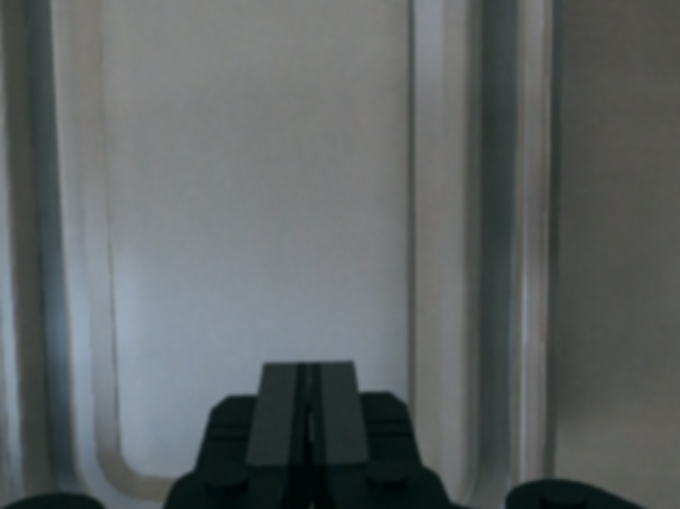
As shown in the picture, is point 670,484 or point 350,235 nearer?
point 350,235

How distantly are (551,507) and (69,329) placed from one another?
5.93 inches

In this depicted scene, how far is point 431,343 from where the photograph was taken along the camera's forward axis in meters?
0.220

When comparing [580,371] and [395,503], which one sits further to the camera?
[580,371]

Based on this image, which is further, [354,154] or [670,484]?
[670,484]

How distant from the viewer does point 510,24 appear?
0.214 meters

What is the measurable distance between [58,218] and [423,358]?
89 millimetres

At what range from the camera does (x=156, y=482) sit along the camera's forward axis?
0.772 feet

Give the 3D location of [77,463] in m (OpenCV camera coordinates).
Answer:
(-0.059, 0.047, 0.239)

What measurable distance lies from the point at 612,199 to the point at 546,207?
7.6 centimetres

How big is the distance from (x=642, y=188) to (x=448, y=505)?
19.0 cm

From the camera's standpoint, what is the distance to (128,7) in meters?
0.215

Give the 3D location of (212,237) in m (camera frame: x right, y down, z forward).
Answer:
(-0.027, -0.004, 0.221)

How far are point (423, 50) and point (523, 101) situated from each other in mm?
23

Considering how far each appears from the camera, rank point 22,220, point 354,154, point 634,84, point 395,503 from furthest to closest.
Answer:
point 634,84 → point 22,220 → point 354,154 → point 395,503

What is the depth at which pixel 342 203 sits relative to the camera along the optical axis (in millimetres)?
215

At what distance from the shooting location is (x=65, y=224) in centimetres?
22.9

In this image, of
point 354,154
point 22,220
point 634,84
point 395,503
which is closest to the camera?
point 395,503

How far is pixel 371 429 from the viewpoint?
140 millimetres

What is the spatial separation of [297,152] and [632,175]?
109mm

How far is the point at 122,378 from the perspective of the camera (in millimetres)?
230

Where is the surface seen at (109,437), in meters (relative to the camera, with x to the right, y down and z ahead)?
(-0.052, 0.041, 0.235)

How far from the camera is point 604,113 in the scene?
27.7cm
